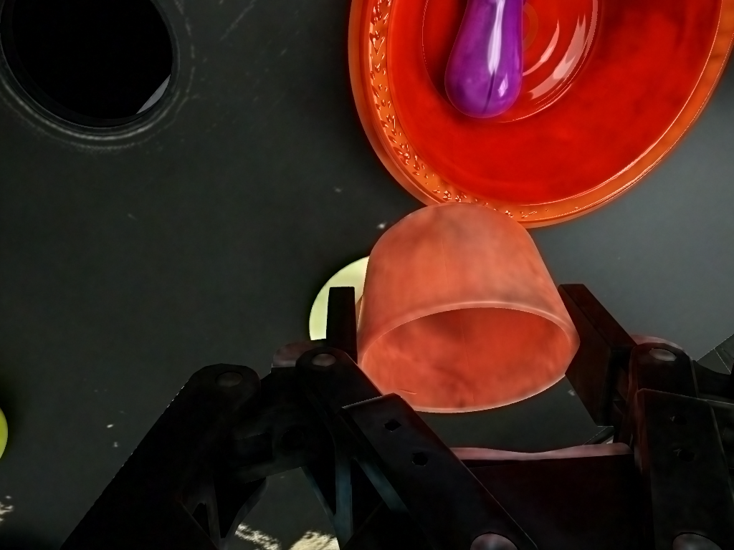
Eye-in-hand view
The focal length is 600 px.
In the wrist camera's image, what's the vertical gap between the purple eggplant toy seen at [492, 64] and the gripper's pointing direction?
up by 58 mm

For the purple eggplant toy seen at [492, 64], what's the left/right correction for the gripper?
right by 38 mm

would 100 mm of forward travel leave the gripper short of the purple eggplant toy seen at [492, 64]
Write 1 for yes and 0 for no.
1

